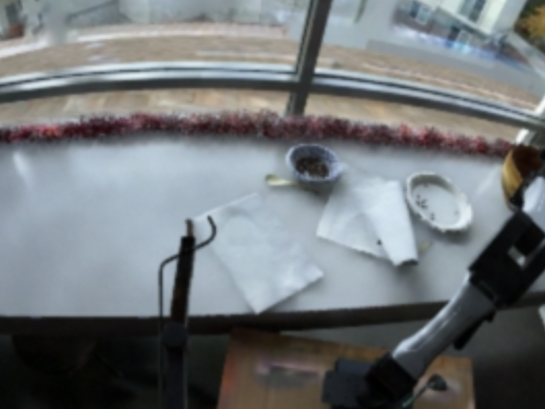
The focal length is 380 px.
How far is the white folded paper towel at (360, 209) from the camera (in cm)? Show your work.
Physical size ≈ 22.9 cm
Edge pixels: (329, 198), (413, 228)
Apparent size = sqrt((413 - 329)^2 + (228 - 198)^2) = 89 px
Depth = focal length * physical size / apparent size = 380 * 22.9 / 89 = 97.8 cm
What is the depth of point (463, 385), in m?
0.816
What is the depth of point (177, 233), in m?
0.845
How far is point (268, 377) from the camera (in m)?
0.762
